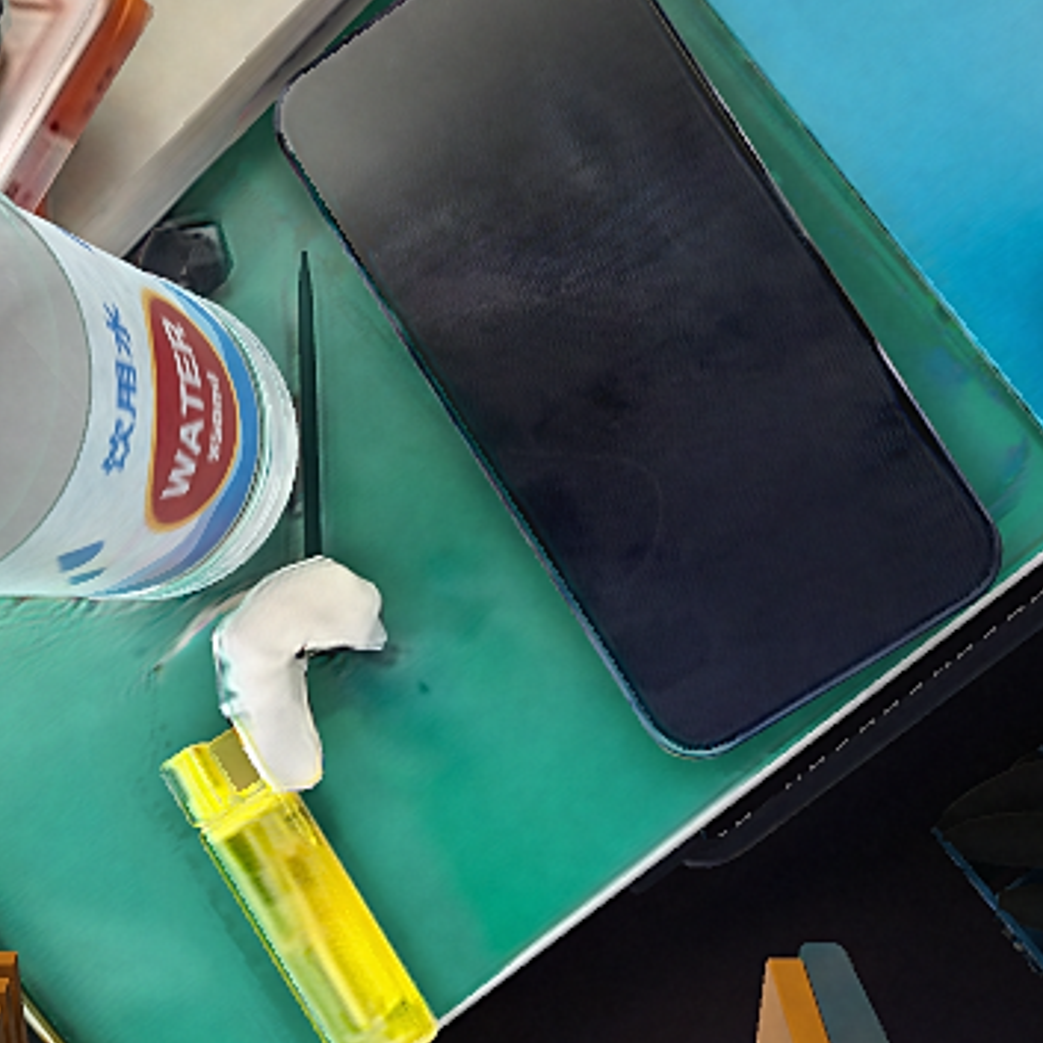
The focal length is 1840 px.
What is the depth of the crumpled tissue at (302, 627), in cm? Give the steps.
True size ~ 4.3 cm
Endpoints: (245, 750), (333, 561)
Apparent size = sqrt((333 - 245)**2 + (750 - 561)**2) = 208 px
Distance from the camera = focal length * true size / apparent size = 1840 * 4.3 / 208 = 38.0 cm
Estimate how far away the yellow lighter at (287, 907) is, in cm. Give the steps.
True size ~ 2.3 cm
Endpoints: (254, 928), (347, 871)
Apparent size = sqrt((347 - 254)**2 + (928 - 871)**2) = 109 px
Distance from the camera = focal length * true size / apparent size = 1840 * 2.3 / 109 = 38.8 cm
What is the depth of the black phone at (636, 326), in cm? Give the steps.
True size ~ 7.7 cm
Endpoints: (464, 436), (800, 223)
Apparent size = sqrt((800 - 464)**2 + (436 - 223)**2) = 398 px
Distance from the camera = focal length * true size / apparent size = 1840 * 7.7 / 398 = 35.6 cm
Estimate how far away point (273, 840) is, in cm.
38.3
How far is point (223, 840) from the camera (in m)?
0.386
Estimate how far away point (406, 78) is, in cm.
36.9
